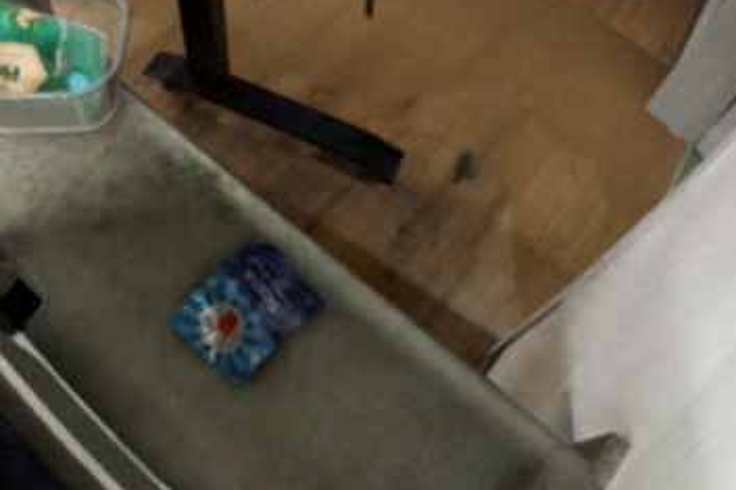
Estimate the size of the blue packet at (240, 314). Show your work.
True size: about 9.6 cm
Edges: (201, 352), (289, 268)
Size in pixels = sqrt((289 - 201)^2 + (352 - 268)^2) = 122 px
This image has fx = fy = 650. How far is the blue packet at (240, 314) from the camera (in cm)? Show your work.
Depth = focal length * true size / size in pixels = 650 * 9.6 / 122 = 51.1 cm
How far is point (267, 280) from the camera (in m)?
0.503
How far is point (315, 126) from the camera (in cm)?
146.2
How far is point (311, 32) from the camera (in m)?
1.777
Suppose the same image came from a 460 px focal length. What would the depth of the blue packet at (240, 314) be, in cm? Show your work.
Depth = focal length * true size / size in pixels = 460 * 9.6 / 122 = 36.2 cm
